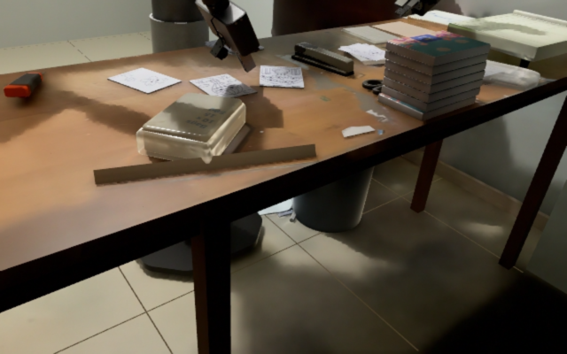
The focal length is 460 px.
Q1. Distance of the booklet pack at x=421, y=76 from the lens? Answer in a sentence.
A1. The booklet pack at x=421, y=76 sits 828 mm from the camera.

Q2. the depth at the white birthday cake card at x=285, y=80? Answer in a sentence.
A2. The distance between the lens and the white birthday cake card at x=285, y=80 is 987 mm.

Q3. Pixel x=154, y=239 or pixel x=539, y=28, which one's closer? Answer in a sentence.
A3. When pixel x=539, y=28 and pixel x=154, y=239 are compared by distance to the camera, the closer is pixel x=154, y=239.

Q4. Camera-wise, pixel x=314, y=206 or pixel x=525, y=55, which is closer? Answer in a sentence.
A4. Pixel x=314, y=206 and pixel x=525, y=55 differ in depth, and the closer of them is pixel x=525, y=55.

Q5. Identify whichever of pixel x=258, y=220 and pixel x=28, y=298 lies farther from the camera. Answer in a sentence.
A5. Looking at pixel x=258, y=220 and pixel x=28, y=298, the one further back is pixel x=258, y=220.

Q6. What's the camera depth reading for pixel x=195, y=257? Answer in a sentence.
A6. In this image, the depth of pixel x=195, y=257 is roughly 719 mm.

